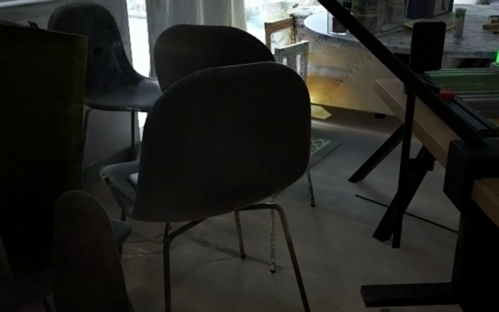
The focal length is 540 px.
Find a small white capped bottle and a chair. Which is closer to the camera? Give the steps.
Small white capped bottle: pixel (461, 15), depth ≈ 163.2 cm
Chair: pixel (253, 111), depth ≈ 113.5 cm
Compare the depths: 113.5 < 163.2
Closer to the camera: chair
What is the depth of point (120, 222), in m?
1.212
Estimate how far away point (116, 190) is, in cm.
134.5
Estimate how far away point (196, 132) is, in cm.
109.8
